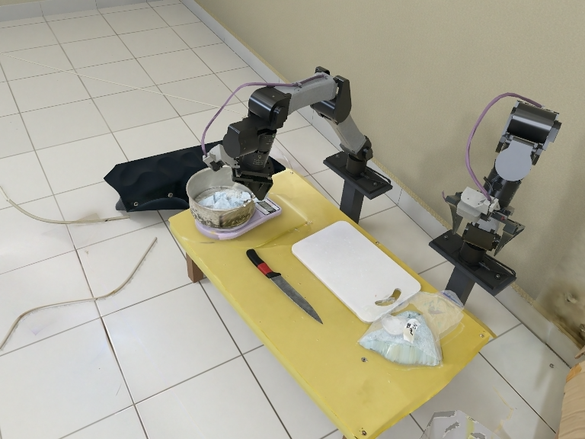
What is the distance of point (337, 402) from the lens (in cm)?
110.3

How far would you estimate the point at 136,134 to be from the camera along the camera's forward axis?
85.50 inches

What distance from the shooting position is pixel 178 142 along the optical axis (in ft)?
7.05

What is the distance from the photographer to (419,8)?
157.6 centimetres

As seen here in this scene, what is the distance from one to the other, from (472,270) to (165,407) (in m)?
0.87

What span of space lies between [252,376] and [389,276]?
1.487 ft

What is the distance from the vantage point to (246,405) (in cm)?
133.3

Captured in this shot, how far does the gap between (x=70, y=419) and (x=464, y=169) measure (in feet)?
4.28

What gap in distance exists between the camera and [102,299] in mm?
1545

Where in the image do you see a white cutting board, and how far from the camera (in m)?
(334, 254), 1.411 m

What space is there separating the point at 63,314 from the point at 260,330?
2.115 feet

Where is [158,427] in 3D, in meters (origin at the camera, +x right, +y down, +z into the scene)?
(-0.328, 0.511, 1.275)

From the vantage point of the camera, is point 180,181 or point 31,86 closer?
point 180,181

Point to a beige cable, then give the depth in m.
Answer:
(20,318), 1.468 m

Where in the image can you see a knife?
(285, 286)

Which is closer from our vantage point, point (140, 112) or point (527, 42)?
point (527, 42)

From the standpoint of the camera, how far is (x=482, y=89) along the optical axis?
146.5 centimetres

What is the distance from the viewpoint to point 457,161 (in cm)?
163.5

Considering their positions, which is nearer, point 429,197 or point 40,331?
point 40,331

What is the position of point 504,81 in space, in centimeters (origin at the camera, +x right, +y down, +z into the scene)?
(56.8, -36.8, 139.4)

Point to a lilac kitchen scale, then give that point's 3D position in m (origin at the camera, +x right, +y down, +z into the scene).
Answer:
(270, 209), at (-0.065, -0.030, 1.507)
